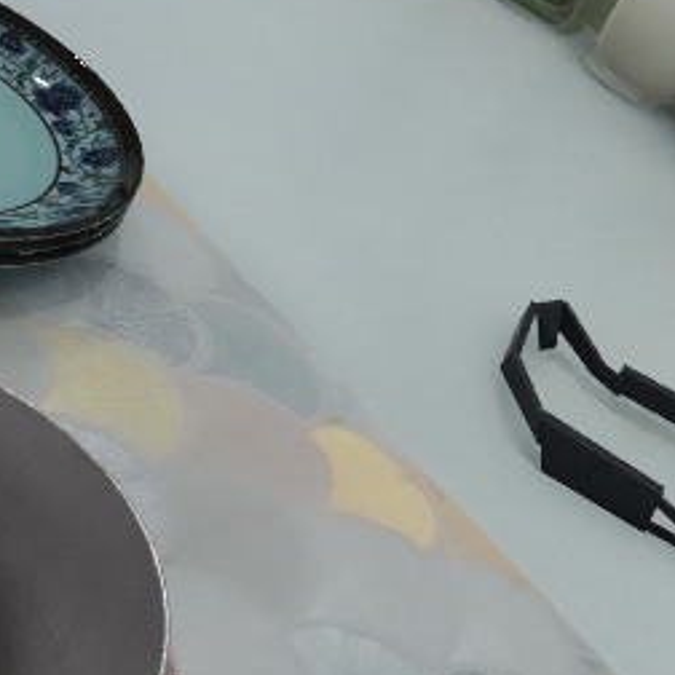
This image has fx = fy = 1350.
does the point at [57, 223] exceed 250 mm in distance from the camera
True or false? true
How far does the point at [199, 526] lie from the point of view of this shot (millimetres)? 407
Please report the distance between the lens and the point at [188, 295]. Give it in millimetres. 505
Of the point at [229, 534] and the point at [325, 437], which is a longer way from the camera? point at [325, 437]
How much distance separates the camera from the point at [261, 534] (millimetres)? 417
